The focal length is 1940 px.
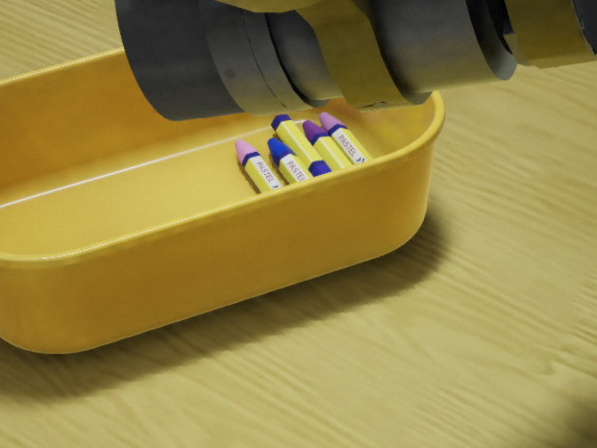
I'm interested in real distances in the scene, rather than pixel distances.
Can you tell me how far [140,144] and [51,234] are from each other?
0.251 ft

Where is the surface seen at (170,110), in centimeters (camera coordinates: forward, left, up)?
(62.9, 4.1, 3.7)

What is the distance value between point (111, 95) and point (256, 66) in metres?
0.398

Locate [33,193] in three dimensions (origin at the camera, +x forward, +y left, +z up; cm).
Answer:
(99.1, 13.5, 1.5)

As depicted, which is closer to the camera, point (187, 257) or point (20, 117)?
point (187, 257)

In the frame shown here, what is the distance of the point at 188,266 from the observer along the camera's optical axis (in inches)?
34.47

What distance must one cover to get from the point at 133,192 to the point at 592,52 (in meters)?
0.438

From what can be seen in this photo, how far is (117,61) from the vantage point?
3.229 ft

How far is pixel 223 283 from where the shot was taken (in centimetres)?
89.2

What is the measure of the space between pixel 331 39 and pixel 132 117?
0.426 meters

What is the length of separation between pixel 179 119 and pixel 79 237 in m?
0.329

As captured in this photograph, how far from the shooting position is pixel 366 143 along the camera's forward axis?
100.5 cm

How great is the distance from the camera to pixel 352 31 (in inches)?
22.91

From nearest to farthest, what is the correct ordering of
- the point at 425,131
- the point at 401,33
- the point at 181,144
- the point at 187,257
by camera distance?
the point at 401,33, the point at 187,257, the point at 425,131, the point at 181,144

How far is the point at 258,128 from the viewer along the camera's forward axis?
1028 mm

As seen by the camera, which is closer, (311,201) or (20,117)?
(311,201)

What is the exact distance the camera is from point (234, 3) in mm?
539

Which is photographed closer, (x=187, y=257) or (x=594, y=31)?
(x=594, y=31)

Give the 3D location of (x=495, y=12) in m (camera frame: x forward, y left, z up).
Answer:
(0.580, -0.059, 0.063)

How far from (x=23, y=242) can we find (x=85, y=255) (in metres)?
0.126

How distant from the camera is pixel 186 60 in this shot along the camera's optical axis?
0.608 metres

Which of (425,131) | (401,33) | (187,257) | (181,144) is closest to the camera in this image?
(401,33)

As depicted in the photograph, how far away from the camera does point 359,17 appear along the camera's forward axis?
57.7cm
